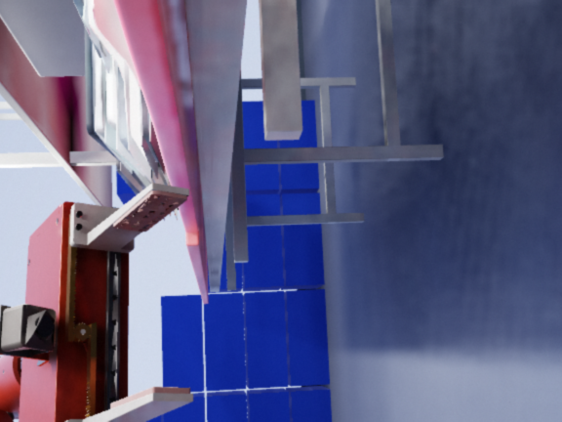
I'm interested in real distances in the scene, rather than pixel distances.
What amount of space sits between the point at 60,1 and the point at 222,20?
0.961 metres

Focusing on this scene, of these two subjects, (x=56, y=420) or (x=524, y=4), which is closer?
(x=56, y=420)

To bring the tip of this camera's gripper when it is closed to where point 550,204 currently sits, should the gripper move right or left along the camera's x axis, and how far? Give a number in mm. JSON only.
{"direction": "right", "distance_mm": 565}

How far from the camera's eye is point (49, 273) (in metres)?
0.493

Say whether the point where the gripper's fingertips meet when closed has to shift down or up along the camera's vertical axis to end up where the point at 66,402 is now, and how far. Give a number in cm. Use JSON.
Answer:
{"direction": "down", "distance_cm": 11.3}

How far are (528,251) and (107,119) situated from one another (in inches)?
47.96

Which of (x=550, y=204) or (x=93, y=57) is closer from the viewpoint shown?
(x=93, y=57)

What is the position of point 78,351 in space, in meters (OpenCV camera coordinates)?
(-0.117, 0.081, 0.466)

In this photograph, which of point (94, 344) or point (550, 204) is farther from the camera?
point (550, 204)

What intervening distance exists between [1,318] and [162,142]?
0.304 metres

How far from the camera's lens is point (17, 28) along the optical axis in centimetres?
154.3

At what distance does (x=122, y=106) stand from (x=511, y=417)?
4.703 feet

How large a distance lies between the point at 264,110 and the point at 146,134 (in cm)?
13.8

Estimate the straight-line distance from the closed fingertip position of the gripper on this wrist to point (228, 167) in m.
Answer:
0.952

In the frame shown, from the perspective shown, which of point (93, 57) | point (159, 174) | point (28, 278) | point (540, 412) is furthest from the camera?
point (540, 412)

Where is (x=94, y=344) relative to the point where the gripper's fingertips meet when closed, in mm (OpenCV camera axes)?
(-104, 82, 363)

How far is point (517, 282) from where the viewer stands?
1843 mm

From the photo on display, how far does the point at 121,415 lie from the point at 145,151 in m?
0.492

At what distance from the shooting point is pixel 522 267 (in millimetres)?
1811

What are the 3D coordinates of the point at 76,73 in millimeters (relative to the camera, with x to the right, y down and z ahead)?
(-459, -308, 1809)

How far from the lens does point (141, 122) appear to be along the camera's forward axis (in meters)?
0.812

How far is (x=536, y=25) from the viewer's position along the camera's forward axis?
66.67 inches

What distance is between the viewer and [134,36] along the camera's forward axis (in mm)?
448

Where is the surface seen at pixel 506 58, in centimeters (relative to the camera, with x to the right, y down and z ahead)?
(53.1, -35.9, 186.6)

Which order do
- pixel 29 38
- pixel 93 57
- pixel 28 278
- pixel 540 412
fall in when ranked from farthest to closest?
pixel 540 412 → pixel 29 38 → pixel 93 57 → pixel 28 278

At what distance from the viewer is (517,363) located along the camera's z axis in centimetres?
185.9

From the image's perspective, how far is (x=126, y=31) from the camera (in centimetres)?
44.2
